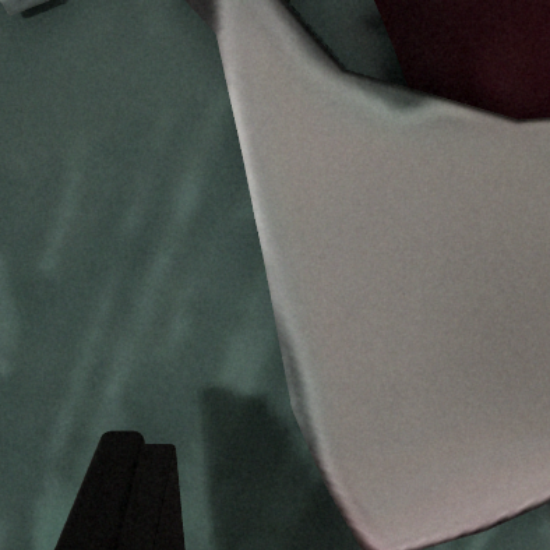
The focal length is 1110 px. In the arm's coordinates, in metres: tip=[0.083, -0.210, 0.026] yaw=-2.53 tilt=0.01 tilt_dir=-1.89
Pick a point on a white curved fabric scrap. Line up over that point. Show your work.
White curved fabric scrap: at (469, 295)
Going straight down, the gripper lands at: (475, 405)
Error right in the picture ≈ -0.002 m
Error up in the picture ≈ 0.015 m
Picture right, in the arm's axes = (cos(yaw), sin(yaw)) = (cos(-2.53), sin(-2.53)) = (-0.819, -0.574)
Picture up, in the arm's axes = (-sin(yaw), cos(yaw)) = (0.574, -0.819)
Move = error right × picture right + error up × picture up = -0.002 × (-0.819, -0.574) + 0.015 × (0.574, -0.819) = (0.010, -0.011) m
Goal = tip + move = (0.083, -0.210) + (0.010, -0.011) = (0.093, -0.221) m
Distance to move = √(0.010² + (-0.011)²) = 0.015 m
Lined up before the move (within 0.02 m)? 0.015 < 0.02, so yes
